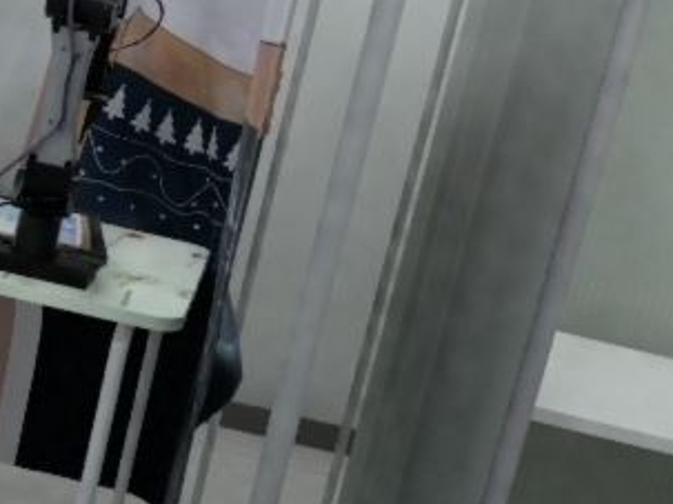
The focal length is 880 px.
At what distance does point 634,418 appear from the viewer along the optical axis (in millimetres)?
1334

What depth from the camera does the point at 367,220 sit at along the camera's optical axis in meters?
2.80

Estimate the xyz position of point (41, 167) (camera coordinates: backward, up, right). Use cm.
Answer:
(-121.0, 12.0, -42.1)

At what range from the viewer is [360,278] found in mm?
2832

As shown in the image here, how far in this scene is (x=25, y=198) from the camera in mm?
1238

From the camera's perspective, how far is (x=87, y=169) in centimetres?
173.7

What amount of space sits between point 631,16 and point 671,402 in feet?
2.93

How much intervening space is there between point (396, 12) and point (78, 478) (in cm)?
153.1

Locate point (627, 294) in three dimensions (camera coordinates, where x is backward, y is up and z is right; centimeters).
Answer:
(-189.4, -8.4, 58.9)

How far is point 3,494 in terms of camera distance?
207.7 centimetres

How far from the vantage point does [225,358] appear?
1.43 meters

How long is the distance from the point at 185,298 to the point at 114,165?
529 millimetres

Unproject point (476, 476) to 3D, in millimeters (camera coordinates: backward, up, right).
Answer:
(-945, -231, 141)

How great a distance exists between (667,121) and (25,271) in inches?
51.06

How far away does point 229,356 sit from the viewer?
1452 mm

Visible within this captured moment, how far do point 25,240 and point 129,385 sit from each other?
0.69m

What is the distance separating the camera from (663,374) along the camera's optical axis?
1.71 meters
